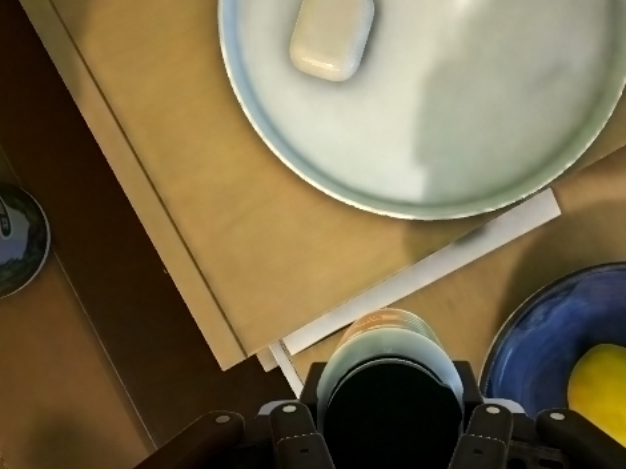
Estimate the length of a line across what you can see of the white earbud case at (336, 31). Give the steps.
True span ≈ 4.4 cm
Endpoints: (297, 19), (365, 40)
Span in the image = sqrt((365 - 297)^2 + (40 - 19)^2) = 71 px
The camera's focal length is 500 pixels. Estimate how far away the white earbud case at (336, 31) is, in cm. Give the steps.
Distance from the camera = focal length * true span / span in the image = 500 * 4.4 / 71 = 31.0 cm
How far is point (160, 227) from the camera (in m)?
0.33
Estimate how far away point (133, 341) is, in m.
0.40
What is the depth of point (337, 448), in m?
0.14
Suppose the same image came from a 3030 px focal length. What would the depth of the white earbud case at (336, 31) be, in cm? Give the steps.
Distance from the camera = focal length * true span / span in the image = 3030 * 4.4 / 71 = 187.8 cm
